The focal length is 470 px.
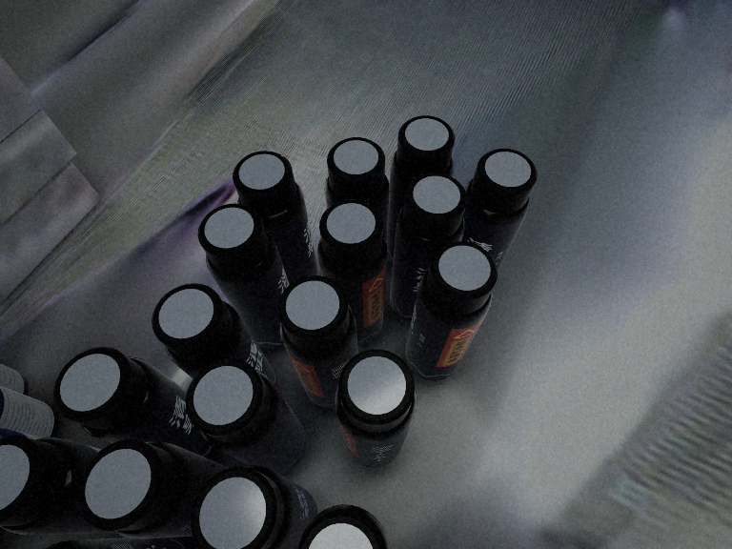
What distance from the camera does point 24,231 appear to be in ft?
0.99

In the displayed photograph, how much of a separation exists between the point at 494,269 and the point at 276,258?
99 mm

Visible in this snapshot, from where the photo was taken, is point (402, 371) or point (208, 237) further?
point (208, 237)

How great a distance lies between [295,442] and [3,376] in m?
0.17

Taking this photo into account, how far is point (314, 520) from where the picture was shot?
0.540 ft

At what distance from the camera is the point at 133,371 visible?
0.572 ft

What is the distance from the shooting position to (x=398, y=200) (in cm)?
25.2

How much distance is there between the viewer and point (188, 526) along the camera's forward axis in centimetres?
18.4

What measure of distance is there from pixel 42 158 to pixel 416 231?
0.25 meters

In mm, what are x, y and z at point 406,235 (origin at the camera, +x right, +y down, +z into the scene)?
(19, -18, 221)

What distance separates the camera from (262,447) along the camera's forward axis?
0.610 ft

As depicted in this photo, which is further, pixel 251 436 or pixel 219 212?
pixel 219 212

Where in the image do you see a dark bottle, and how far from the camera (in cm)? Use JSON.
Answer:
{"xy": [367, 428], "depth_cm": 17.0}

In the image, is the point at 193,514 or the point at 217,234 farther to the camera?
the point at 217,234

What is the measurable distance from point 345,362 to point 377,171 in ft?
0.29

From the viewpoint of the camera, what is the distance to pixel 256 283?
0.21 metres

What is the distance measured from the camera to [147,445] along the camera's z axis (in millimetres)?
159

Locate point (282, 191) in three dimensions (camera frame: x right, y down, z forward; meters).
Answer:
(-0.038, -0.038, 0.212)
